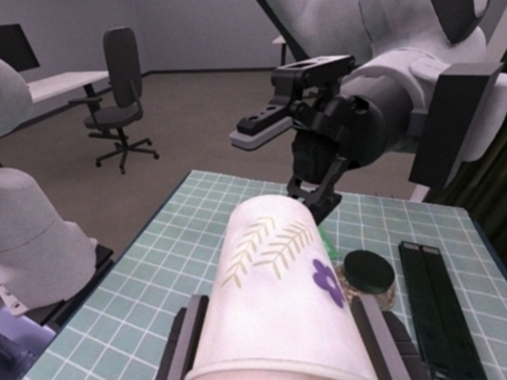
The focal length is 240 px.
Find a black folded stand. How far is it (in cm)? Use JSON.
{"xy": [450, 376], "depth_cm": 30.0}
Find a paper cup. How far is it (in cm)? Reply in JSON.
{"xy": [307, 352], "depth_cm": 6.8}
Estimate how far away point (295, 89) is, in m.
0.152
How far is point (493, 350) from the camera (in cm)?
32.9
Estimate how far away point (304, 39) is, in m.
0.297
